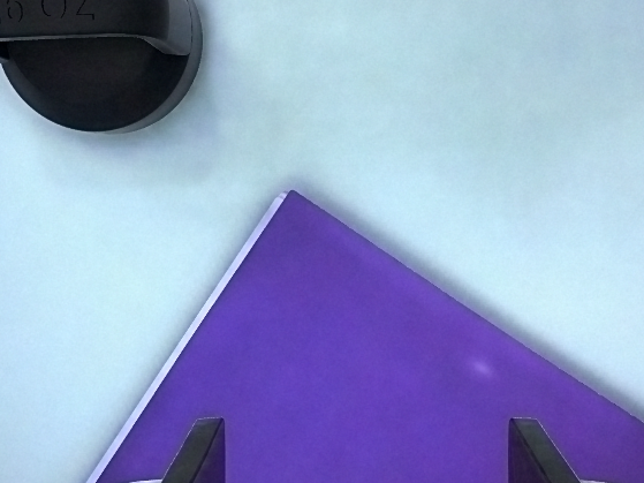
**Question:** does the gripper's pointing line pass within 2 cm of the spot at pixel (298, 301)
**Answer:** no

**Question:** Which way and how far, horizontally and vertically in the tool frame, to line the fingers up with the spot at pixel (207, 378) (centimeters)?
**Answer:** left 6, down 1

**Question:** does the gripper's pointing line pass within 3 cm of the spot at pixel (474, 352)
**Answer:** no

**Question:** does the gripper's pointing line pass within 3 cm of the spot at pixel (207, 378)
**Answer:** no

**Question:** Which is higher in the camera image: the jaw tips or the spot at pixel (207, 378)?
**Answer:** the spot at pixel (207, 378)

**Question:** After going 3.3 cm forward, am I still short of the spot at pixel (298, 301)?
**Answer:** yes

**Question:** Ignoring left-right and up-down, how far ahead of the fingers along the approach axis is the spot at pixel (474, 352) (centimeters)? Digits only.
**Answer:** 7

